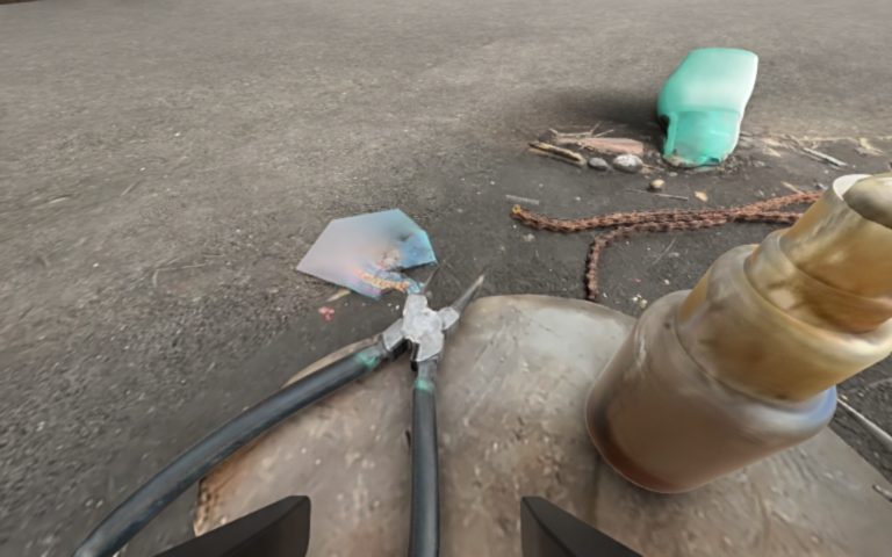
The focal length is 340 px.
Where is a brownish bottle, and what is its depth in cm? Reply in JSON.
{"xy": [727, 407], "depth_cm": 7.0}
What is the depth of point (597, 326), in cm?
15.2
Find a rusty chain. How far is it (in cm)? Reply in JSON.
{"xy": [590, 282], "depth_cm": 26.0}
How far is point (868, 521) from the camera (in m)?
0.10
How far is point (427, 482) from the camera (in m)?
0.10
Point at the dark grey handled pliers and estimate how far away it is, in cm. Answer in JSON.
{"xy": [336, 375], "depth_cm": 12.5}
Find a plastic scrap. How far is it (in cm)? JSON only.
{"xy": [382, 251], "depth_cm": 25.5}
